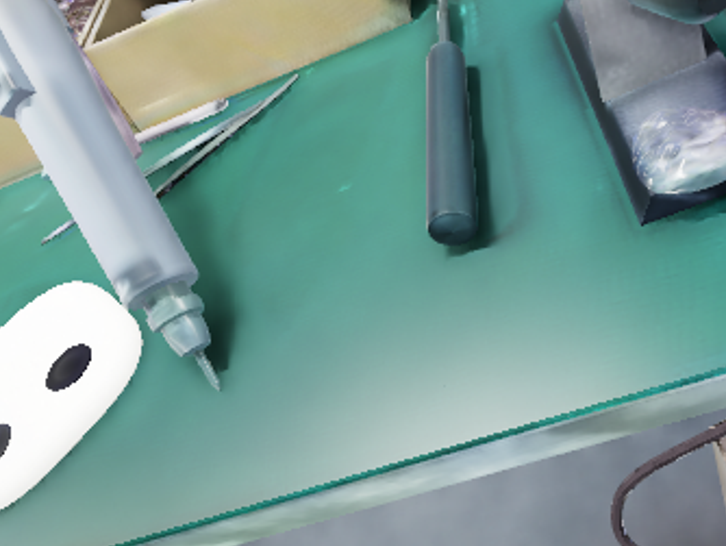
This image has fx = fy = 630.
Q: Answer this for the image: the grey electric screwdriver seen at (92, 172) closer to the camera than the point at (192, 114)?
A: Yes
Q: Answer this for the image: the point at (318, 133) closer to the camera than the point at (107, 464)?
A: No
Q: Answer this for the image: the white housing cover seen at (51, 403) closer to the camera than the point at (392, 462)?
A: No
